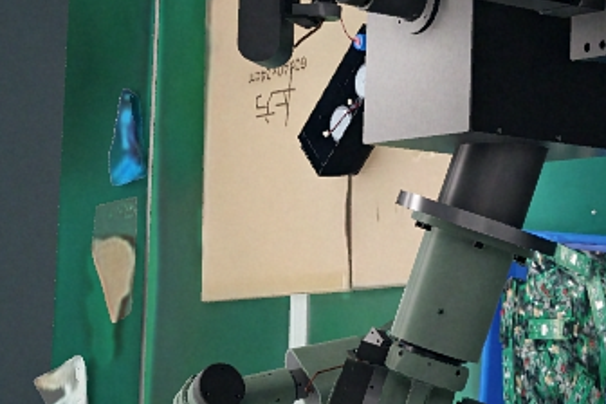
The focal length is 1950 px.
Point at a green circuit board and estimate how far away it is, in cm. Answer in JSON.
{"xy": [601, 325], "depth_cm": 245.5}
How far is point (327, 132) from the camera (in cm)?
282.4
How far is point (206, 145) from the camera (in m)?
3.21
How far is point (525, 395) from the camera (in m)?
2.57
